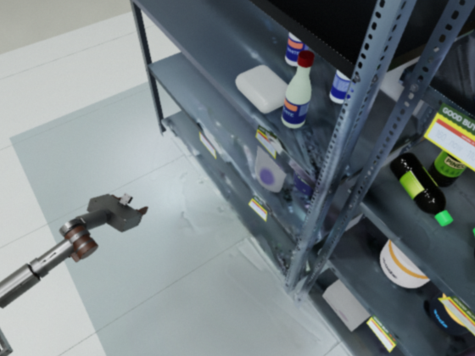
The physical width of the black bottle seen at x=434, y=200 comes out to 6.4 centimetres.
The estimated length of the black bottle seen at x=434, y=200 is 16.4 centimetres.
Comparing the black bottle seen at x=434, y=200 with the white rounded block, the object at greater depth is the white rounded block.
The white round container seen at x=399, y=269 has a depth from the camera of 113.5 centimetres.
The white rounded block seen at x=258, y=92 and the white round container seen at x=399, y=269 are 67.8 centimetres apart.
